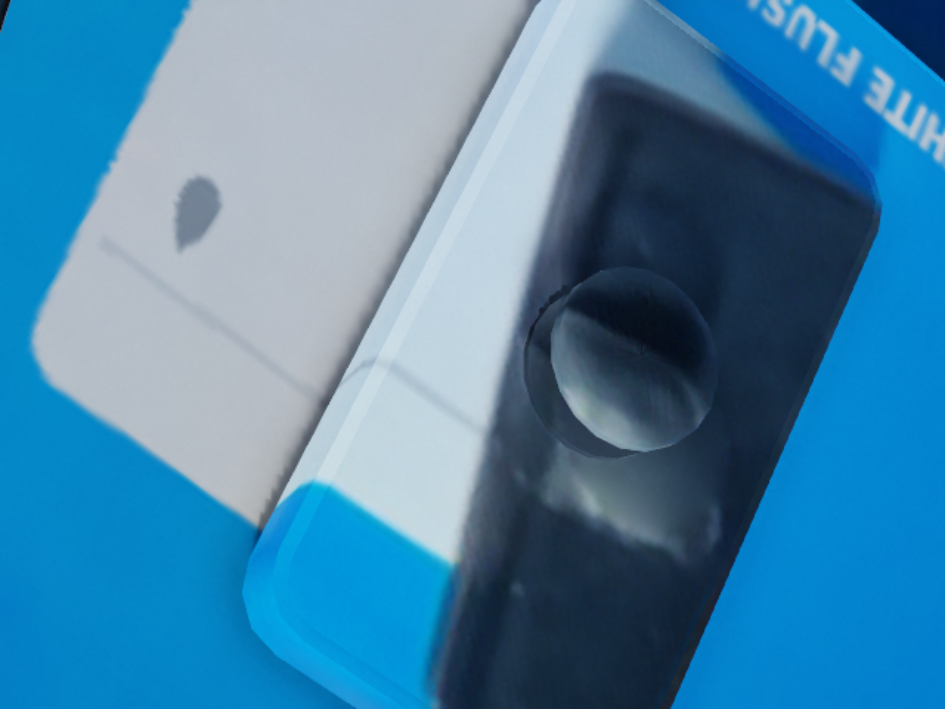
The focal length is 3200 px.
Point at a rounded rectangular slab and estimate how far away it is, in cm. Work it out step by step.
Position in the image: (505, 381)
Edge pixels: (387, 292), (766, 489)
Size in the image = sqrt((766 - 387)^2 + (489 - 292)^2) = 427 px
Actual size: about 9.3 cm
Distance from the camera = focal length * actual size / size in the image = 3200 * 9.3 / 427 = 69.7 cm
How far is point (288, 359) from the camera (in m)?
0.65
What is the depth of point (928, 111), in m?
0.74
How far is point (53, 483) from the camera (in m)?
0.61
